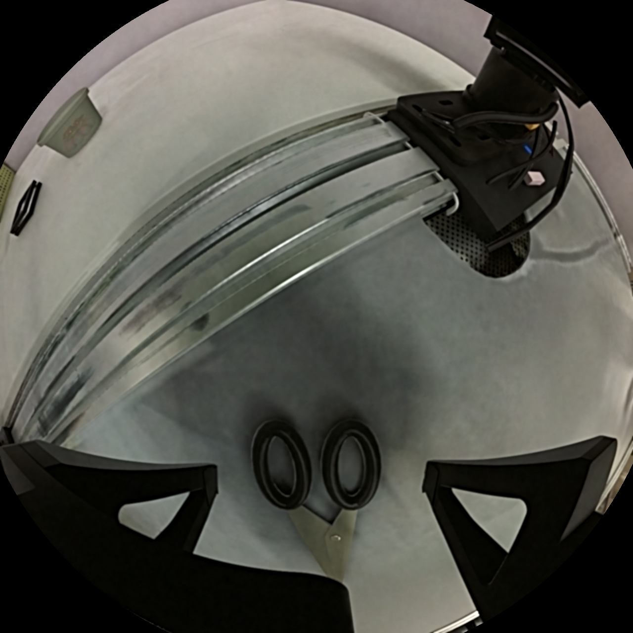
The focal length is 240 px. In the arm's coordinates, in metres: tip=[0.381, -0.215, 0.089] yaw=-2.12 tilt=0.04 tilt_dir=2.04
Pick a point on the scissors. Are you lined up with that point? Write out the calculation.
Scissors: pixel (322, 541)
Where the gripper would land: (321, 463)
Offset right in the picture ≈ 0.002 m
Offset up in the picture ≈ -0.062 m
Picture right, in the arm's axes = (cos(yaw), sin(yaw)) = (cos(-2.12), sin(-2.12)) = (-0.522, -0.853)
Picture up, in the arm's axes = (-sin(yaw), cos(yaw)) = (0.853, -0.522)
Move = offset right × picture right + offset up × picture up = 0.002 × (-0.522, -0.853) + (-0.062) × (0.853, -0.522) = (-0.054, 0.031) m
Goal = tip + move = (0.381, -0.215) + (-0.054, 0.031) = (0.327, -0.184) m
Length of the move = √((-0.054)² + 0.031²) = 0.062 m
Lined up (within 0.02 m)? 0.062 ≥ 0.02, so no
